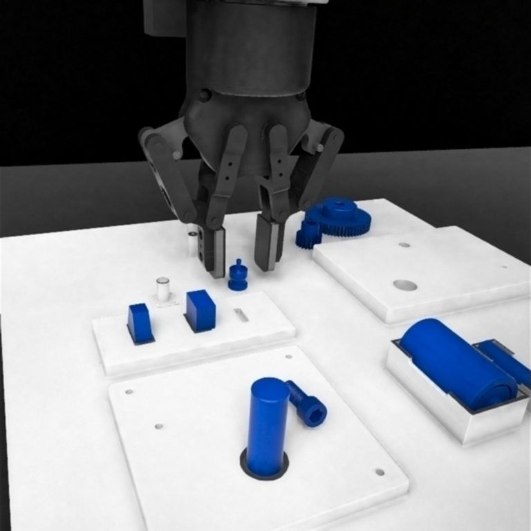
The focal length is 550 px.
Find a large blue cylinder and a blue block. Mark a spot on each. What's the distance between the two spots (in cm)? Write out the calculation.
Large blue cylinder: pixel (431, 343), depth ≈ 29.8 cm
Blue block: pixel (135, 325), depth ≈ 31.5 cm
Gap across the image ≈ 16.4 cm
Depth gap = 31.5 - 29.8 = 1.7 cm
Total distance = sqrt(gap across the image^2 + depth gap^2) = sqrt(16.4^2 + 1.7^2) = 16.5 cm
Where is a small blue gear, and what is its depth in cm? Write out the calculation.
Location: (307, 240)
Edges: (307, 248), (311, 219)
Size in the image = sqrt((311 - 307)^2 + (248 - 219)^2) = 29 px
Real size ≈ 2.6 cm
Distance from the camera = focal length * real size / size in the image = 550 * 2.6 / 29 = 49.3 cm
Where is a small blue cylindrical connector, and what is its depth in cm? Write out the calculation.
Location: (238, 274)
Edges: (237, 258), (237, 291)
Size in the image = 291 - 258 = 33 px
Real size ≈ 2.4 cm
Distance from the camera = focal length * real size / size in the image = 550 * 2.4 / 33 = 40.0 cm
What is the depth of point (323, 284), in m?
0.414
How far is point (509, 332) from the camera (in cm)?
37.0
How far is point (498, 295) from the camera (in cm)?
40.2
